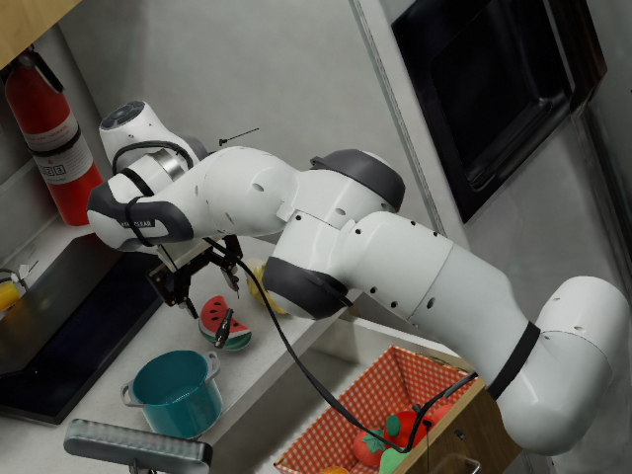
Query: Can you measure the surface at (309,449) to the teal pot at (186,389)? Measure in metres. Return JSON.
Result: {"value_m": 0.20}
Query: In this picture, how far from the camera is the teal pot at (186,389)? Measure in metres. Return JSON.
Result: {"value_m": 3.64}
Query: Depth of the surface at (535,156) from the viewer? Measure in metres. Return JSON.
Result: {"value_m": 3.73}
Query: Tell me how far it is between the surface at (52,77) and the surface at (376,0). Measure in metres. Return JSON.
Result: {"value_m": 0.67}
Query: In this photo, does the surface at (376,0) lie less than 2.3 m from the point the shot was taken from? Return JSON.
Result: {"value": false}
